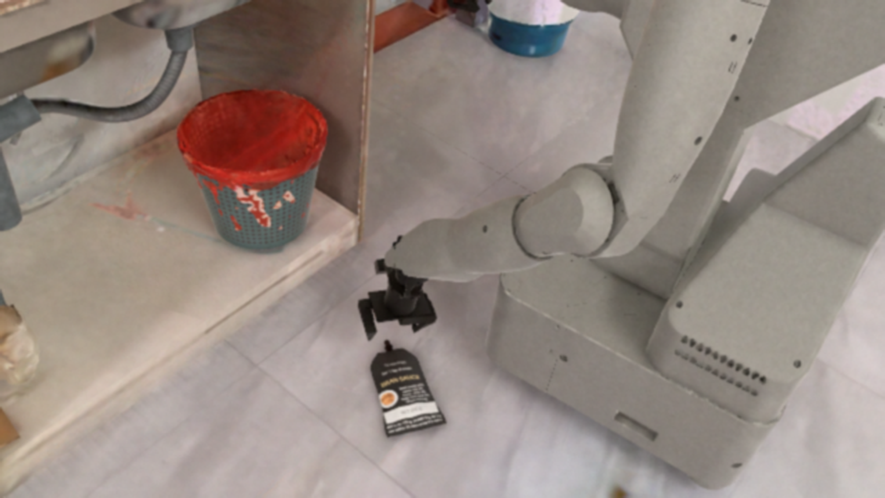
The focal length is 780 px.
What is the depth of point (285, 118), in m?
1.59
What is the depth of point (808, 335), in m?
1.12
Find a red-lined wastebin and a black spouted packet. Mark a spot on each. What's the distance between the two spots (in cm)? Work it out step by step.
Red-lined wastebin: at (249, 137), depth ≈ 161.6 cm
Black spouted packet: at (394, 370), depth ≈ 147.5 cm
Gap across the image ≈ 55.6 cm
Depth gap = 161.6 - 147.5 = 14.1 cm
Total distance = sqrt(gap across the image^2 + depth gap^2) = sqrt(55.6^2 + 14.1^2) = 57.4 cm
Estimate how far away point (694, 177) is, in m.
1.17
